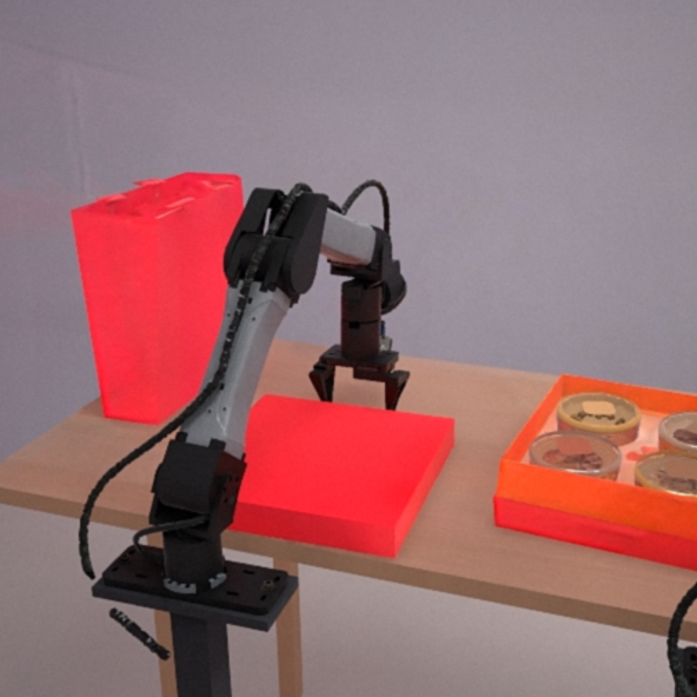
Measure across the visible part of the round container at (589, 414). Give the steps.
Real span ~ 11.3 cm
Edge pixels: (556, 414), (641, 414)
Span in the image = 641 - 556 = 85 px
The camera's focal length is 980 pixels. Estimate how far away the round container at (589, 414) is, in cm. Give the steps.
Depth = focal length * real span / span in the image = 980 * 11.3 / 85 = 130.3 cm
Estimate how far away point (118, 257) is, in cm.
138.8
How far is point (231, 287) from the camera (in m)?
1.117
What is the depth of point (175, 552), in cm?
103.8
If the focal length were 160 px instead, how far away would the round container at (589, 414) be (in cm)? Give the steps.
Depth = focal length * real span / span in the image = 160 * 11.3 / 85 = 21.3 cm
